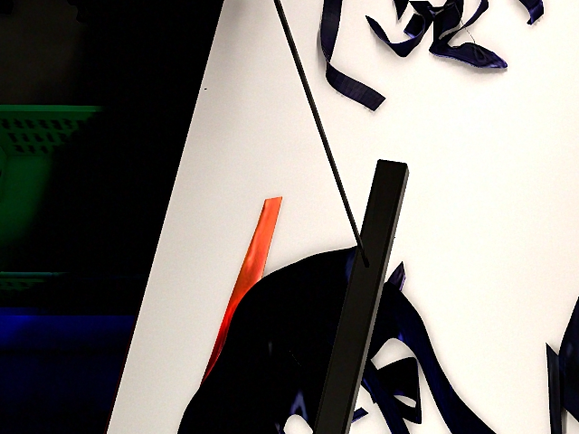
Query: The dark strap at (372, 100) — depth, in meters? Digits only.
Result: 4.61
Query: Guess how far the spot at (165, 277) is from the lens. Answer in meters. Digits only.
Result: 4.54
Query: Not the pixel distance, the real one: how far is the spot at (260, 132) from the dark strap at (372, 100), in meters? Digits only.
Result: 0.23
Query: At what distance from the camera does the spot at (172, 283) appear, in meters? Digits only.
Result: 4.53
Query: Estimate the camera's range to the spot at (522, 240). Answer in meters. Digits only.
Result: 4.45
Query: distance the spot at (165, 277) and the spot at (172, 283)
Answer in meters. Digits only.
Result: 0.02
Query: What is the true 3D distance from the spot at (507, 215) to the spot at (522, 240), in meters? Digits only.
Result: 0.06
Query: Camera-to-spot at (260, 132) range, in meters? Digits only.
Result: 4.63
